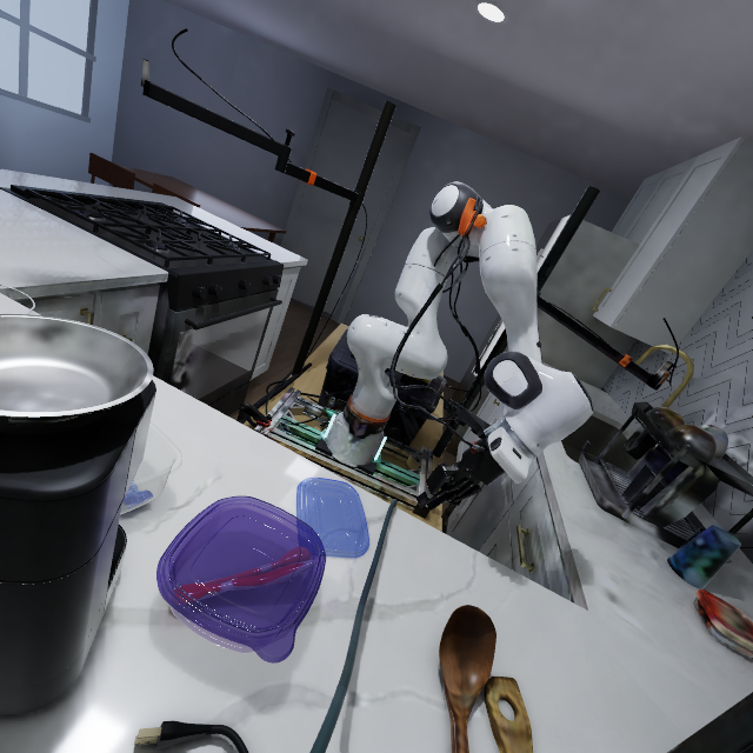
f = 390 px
In the real world, the longest dimension of the blue-green cylindrical container located at (712, 541) is about 150 mm.
From where the picture was taken, the power cord located at (166, 728) is about 328 mm away.
The width of the purple lid located at (228, 588) is about 172 mm.
Of the steel bowl located at (39, 351) and the purple lid located at (228, 588), the one with the larger depth is the purple lid.
Given the purple lunch box located at (206, 635) and the dish rack, the farther one from the lens is the dish rack.
The dark wooden spoon has a depth from the camera of 498 mm.
